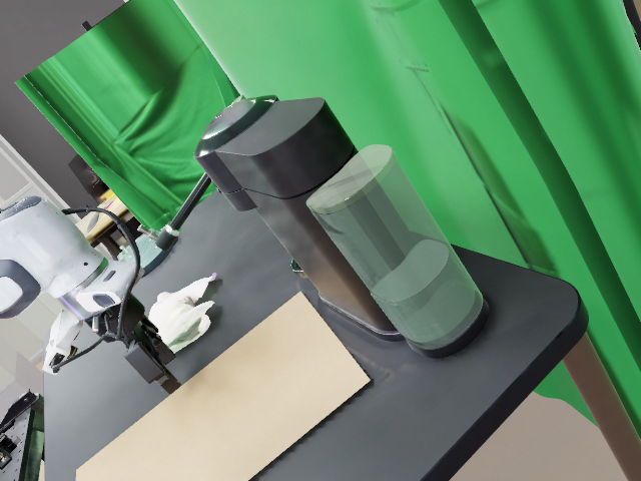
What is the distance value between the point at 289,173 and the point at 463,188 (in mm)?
381

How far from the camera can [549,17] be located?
0.531 meters

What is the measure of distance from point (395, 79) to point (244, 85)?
0.717m

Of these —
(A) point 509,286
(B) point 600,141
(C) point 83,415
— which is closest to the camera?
(B) point 600,141

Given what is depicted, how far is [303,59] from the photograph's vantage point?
1044 millimetres

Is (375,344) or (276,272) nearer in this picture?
(375,344)

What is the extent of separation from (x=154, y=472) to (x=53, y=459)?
0.313 m

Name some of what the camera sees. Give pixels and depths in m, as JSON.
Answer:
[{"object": "brown rectangular sheet", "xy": [230, 438], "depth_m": 0.776}, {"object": "black stand", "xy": [168, 239], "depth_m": 1.131}, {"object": "black coffee machine", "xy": [254, 144], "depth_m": 0.660}, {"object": "white towel", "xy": [173, 311], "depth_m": 1.137}, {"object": "water tank lid", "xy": [337, 195], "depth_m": 0.584}]

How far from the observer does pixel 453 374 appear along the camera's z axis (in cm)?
64.3

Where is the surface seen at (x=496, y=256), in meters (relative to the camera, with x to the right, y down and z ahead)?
(0.295, 0.026, 1.000)

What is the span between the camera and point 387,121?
0.972m

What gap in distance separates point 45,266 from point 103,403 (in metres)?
0.389

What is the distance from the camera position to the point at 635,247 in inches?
25.68

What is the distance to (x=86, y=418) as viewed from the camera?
107.0cm

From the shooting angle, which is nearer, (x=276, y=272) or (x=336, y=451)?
(x=336, y=451)

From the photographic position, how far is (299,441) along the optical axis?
2.296ft

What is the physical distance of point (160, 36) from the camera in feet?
5.841

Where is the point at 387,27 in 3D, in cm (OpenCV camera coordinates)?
(8.4, -26.9, 75.2)
